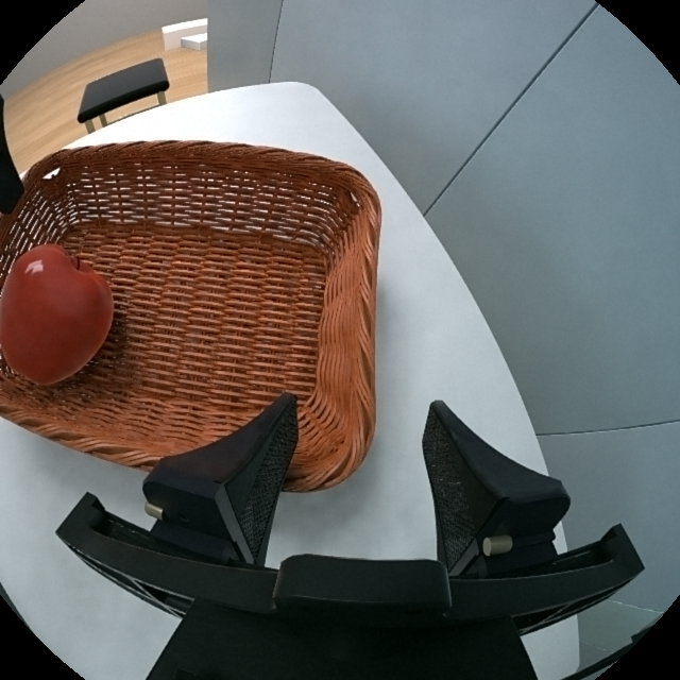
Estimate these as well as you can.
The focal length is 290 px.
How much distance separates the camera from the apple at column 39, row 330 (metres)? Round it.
0.09 m
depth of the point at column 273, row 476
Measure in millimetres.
91 mm
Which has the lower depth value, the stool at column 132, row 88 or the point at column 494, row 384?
The point at column 494, row 384
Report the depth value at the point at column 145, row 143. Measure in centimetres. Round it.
14 cm
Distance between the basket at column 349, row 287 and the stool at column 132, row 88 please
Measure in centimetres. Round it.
125 cm
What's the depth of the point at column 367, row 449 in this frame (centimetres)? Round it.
13 cm
